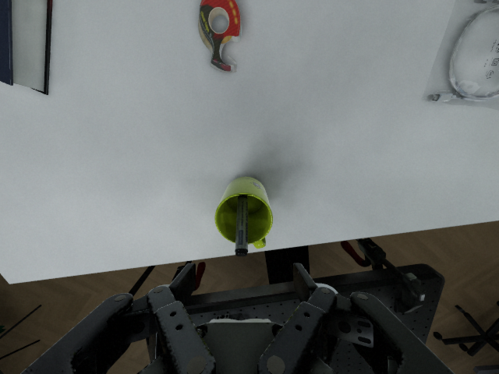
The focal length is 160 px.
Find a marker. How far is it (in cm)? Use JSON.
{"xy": [242, 241], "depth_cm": 22.4}
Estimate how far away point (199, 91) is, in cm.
25.9
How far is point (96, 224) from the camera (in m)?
0.34
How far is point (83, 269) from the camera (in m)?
0.38
